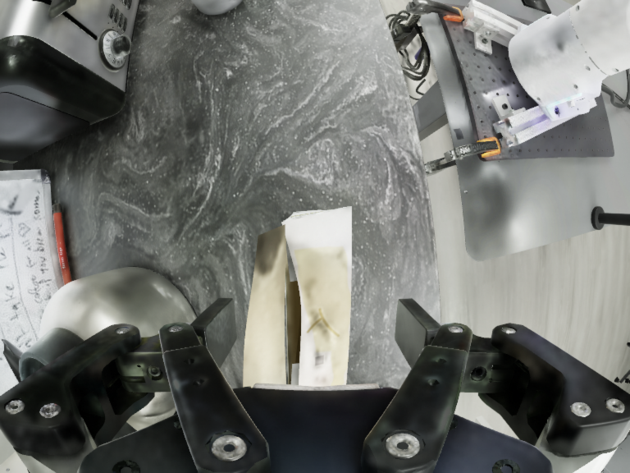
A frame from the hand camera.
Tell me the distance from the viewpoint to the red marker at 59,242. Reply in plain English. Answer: The image puts the red marker at 59,242 at a depth of 261 mm.
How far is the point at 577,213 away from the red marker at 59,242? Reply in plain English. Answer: In the real scene, the point at 577,213 and the red marker at 59,242 are separated by 889 mm, point to point.
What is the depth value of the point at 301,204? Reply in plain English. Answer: The z-distance from the camera to the point at 301,204 is 275 mm.
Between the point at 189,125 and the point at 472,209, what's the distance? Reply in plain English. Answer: The vector from the point at 189,125 to the point at 472,209 has a length of 417 mm.
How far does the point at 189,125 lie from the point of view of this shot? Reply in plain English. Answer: The camera is separated from the point at 189,125 by 266 mm.
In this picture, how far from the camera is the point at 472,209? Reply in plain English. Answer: The point at 472,209 lies at roughly 403 mm from the camera.
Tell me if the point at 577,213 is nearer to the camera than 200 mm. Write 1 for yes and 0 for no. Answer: 0
